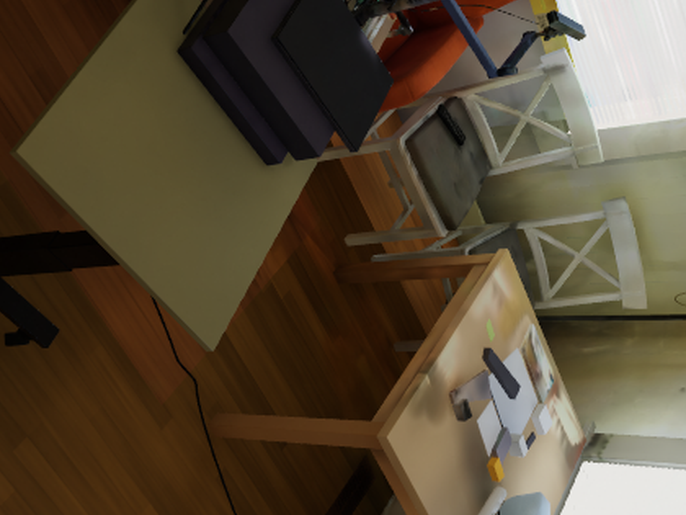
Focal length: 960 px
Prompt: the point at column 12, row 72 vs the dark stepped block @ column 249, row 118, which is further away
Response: The point at column 12, row 72.

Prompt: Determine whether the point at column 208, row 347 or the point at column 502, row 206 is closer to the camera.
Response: The point at column 208, row 347.

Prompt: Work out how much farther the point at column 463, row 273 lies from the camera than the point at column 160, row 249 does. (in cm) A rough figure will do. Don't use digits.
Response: One hundred twenty-nine centimetres.

